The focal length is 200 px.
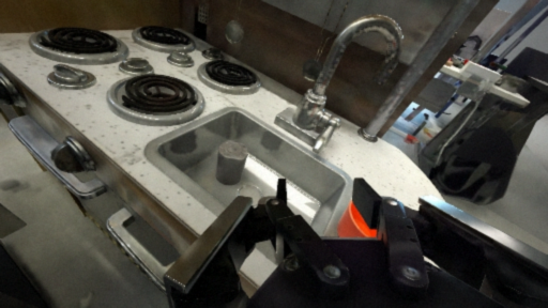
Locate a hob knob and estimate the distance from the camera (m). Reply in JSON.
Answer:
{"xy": [128, 64], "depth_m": 0.353}

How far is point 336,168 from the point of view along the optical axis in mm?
325

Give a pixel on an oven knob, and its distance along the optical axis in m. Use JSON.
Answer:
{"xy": [70, 164], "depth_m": 0.270}

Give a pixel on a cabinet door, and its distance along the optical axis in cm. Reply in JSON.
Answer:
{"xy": [155, 246], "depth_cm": 33.7}

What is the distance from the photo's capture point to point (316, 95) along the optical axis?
32.0cm

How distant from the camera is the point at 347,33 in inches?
10.37

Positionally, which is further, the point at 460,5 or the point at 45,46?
the point at 45,46

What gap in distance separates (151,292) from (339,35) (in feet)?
2.551

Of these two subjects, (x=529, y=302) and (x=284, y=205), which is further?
(x=284, y=205)

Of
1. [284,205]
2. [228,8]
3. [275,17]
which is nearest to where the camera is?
[284,205]

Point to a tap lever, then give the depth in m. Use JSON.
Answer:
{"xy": [334, 125], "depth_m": 0.328}

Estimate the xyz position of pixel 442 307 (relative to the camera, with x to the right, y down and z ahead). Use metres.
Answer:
(0.051, 0.047, 0.062)

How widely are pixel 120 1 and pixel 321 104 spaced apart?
49.5 cm

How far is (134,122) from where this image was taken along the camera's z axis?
0.905 ft

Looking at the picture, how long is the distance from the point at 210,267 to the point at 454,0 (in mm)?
423

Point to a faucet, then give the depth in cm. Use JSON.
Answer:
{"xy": [369, 26], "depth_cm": 25.6}

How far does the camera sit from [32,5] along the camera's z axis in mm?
349

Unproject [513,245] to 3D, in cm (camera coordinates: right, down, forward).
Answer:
(9.2, 3.5, 7.8)

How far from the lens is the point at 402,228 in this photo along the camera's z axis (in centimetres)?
8.8

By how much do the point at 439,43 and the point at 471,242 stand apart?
32.7 cm

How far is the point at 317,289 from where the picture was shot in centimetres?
6.9

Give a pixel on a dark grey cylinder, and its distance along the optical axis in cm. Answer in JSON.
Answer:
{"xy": [237, 160], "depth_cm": 29.4}

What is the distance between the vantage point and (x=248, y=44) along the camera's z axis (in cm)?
50.1
